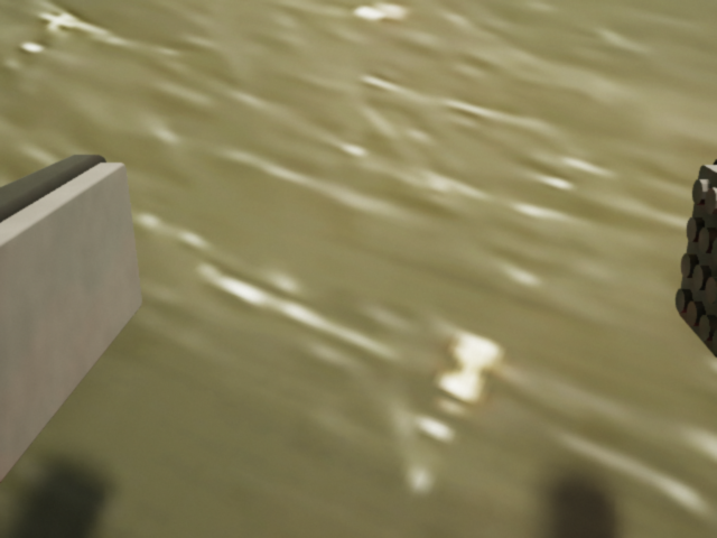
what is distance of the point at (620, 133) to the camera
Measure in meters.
Around 0.183 meters.

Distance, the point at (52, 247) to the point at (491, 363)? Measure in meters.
Around 0.086 meters.

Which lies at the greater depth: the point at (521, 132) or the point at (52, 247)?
The point at (521, 132).

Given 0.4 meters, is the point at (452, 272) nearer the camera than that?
Yes.

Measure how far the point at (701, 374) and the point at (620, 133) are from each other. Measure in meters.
Around 0.071 meters.

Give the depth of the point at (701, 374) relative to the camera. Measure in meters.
Around 0.135 meters.

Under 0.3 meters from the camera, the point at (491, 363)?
Yes.

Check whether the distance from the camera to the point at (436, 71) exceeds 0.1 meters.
Yes.

